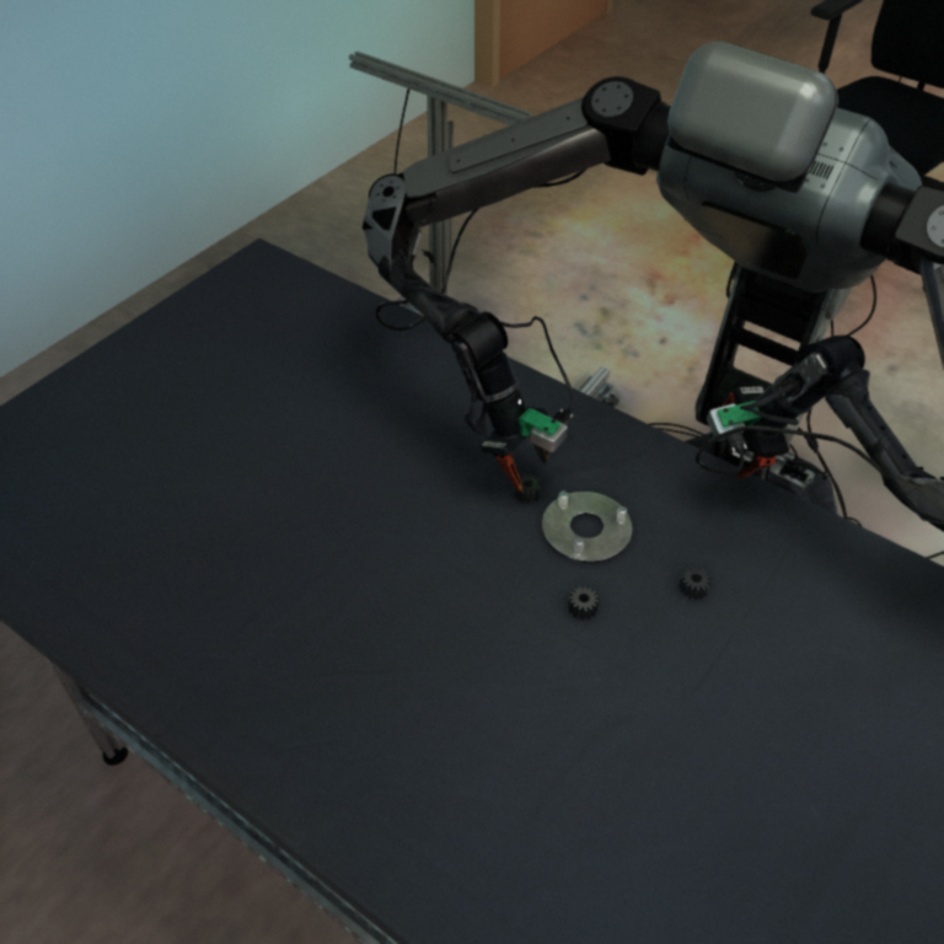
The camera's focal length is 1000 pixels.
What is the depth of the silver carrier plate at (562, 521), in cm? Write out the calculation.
Physical span: about 13.6 cm
Edges: (542, 527), (631, 527)
Span in pixels = 631 - 542 = 89 px
Distance = focal length * physical span / span in pixels = 1000 * 13.6 / 89 = 152.8 cm
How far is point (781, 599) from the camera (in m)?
1.442
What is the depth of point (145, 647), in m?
1.390
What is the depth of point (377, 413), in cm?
170.7
